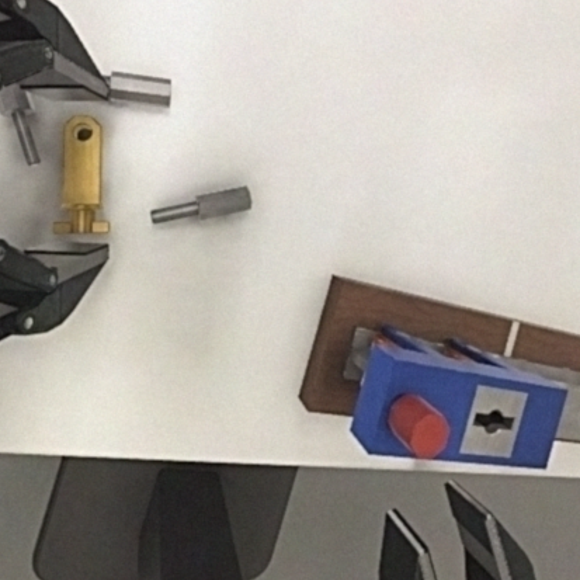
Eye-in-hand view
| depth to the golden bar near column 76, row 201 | 6 in |
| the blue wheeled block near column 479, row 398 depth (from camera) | 8 in |
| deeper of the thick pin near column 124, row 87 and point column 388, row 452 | point column 388, row 452 |
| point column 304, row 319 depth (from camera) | 9 in |
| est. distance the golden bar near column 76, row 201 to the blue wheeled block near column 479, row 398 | 9 in |
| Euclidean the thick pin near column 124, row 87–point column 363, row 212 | 6 in |
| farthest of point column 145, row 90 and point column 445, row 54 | point column 445, row 54 |
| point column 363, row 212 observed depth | 9 in |
